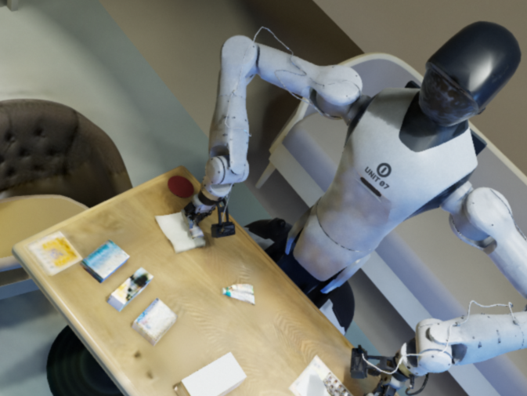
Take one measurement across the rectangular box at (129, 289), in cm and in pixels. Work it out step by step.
Real size ≈ 12.8 cm
Endpoints: (112, 306), (148, 272)
Apparent size = √((148 - 112)² + (306 - 272)²) = 50 px
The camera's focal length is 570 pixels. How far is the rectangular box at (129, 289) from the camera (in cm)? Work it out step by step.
Depth = focal length · real size / apparent size = 570 · 12.8 / 50 = 145.9 cm
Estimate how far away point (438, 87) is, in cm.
121.9
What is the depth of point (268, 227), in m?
2.359
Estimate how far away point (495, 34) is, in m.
1.161
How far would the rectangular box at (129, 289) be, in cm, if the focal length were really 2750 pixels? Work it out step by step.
Depth = focal length · real size / apparent size = 2750 · 12.8 / 50 = 704.0 cm
